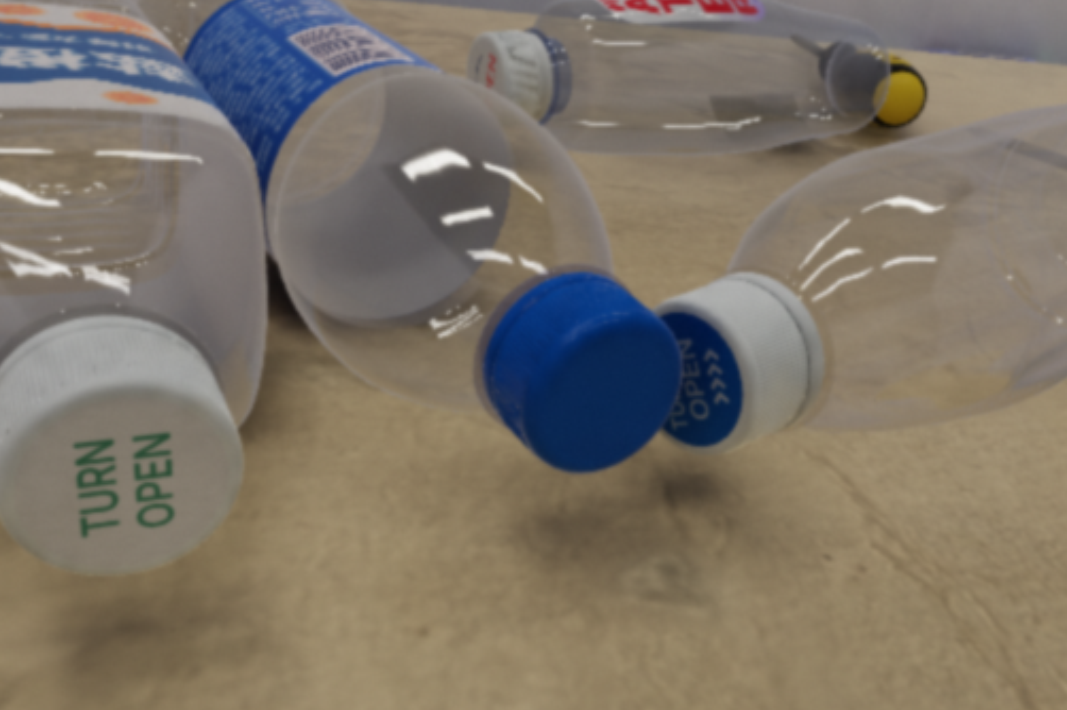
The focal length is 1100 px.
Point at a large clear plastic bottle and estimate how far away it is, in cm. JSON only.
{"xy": [1008, 203], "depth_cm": 22.1}
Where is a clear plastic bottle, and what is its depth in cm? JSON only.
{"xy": [668, 43], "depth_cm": 37.8}
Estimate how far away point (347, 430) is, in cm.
21.6
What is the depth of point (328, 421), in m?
0.218
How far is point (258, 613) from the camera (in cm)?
16.7
